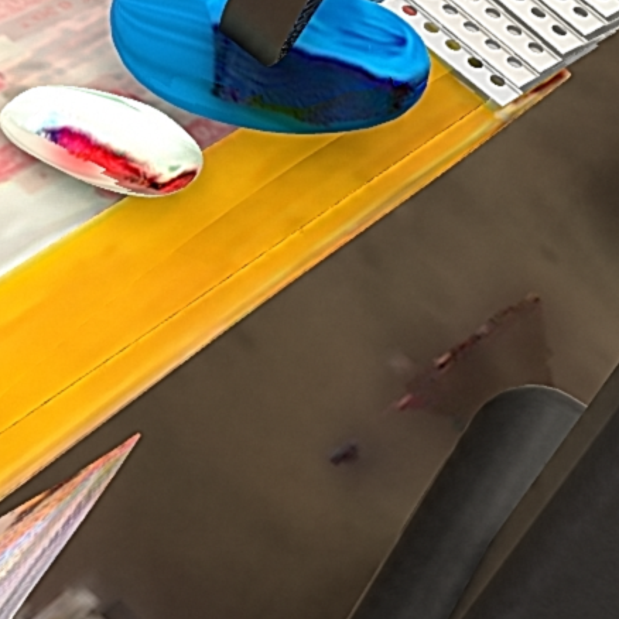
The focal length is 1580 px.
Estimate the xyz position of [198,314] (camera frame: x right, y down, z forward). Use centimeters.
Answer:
(-4.1, 0.2, 57.8)

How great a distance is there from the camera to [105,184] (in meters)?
0.59

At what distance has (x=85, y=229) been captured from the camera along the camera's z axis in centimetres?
58.1

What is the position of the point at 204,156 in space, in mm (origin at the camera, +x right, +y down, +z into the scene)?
(-42, -61, 625)

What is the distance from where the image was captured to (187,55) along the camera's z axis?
23.77 inches

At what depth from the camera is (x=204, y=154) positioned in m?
0.63

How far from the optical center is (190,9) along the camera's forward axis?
60.5cm

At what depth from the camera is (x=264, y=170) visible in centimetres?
63.3

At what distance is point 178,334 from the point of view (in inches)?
22.40

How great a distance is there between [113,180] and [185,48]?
62mm

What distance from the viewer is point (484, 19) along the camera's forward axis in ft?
2.39
